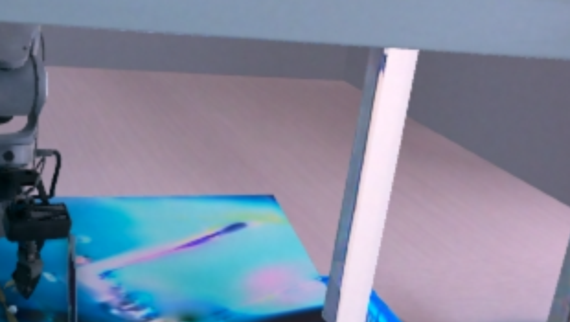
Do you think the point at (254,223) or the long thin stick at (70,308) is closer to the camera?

The long thin stick at (70,308) is the nearer one.

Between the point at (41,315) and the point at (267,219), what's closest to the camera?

The closer one is the point at (41,315).

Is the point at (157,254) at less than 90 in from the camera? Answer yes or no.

yes

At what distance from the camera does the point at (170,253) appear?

Roughly 45.9 in.

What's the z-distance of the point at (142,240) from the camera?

Estimated at 46.9 in.

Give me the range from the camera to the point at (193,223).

Around 50.3 in.

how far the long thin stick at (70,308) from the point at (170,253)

It's about 9.0 in.

